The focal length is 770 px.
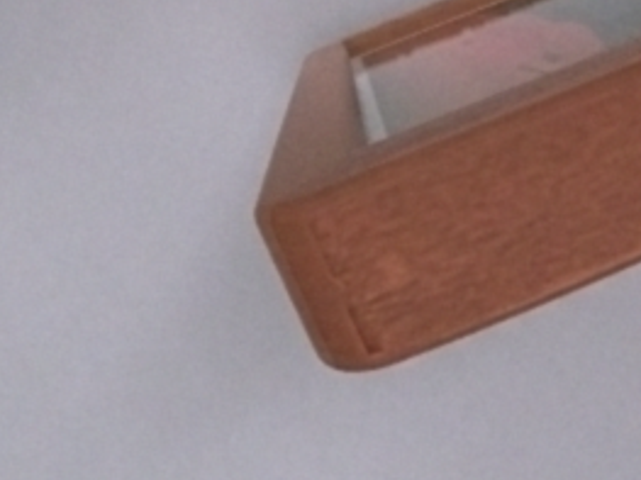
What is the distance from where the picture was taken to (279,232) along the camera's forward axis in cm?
8.1

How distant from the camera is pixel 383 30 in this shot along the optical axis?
0.22 m

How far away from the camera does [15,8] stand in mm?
275

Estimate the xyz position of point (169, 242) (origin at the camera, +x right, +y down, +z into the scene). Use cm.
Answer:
(-5.0, 0.1, 25.3)

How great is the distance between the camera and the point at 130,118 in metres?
0.26

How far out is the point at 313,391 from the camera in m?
0.24

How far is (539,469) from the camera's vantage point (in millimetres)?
223

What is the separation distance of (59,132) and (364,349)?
21.3cm

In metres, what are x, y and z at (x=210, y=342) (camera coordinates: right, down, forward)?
(-0.036, 0.033, 0.247)

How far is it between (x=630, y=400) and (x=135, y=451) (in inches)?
6.29

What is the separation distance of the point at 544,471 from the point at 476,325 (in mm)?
163

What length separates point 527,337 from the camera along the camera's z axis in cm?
22.8

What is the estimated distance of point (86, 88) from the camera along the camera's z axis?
0.27 m

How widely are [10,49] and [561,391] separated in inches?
9.07

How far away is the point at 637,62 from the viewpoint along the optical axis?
0.243 ft

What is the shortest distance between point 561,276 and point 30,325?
22.3 cm

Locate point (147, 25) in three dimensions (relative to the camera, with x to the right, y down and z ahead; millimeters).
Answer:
(-63, -75, 263)
